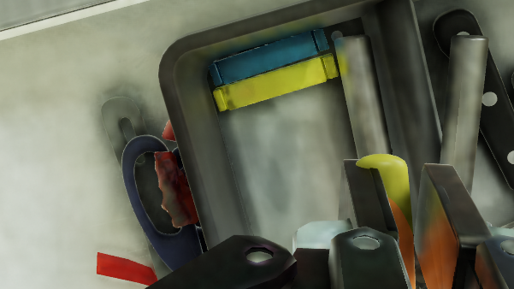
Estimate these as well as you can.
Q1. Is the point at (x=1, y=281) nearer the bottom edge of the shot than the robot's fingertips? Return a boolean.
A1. True

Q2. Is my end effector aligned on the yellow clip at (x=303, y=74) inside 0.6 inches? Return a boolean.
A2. False

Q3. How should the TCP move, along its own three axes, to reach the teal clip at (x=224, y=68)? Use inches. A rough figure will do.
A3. Left: 2 inches; down: 1 inch; forward: 8 inches

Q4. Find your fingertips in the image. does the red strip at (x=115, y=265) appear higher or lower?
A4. Lower

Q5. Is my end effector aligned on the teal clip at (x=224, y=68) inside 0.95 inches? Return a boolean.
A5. False

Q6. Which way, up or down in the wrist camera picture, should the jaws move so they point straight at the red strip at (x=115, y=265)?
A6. Down

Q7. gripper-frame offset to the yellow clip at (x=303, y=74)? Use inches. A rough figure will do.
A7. Left: 1 inch, down: 1 inch and forward: 8 inches

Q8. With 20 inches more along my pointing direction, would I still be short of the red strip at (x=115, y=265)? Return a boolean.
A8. False

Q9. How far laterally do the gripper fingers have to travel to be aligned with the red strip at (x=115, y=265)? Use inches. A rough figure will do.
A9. Left: 5 inches

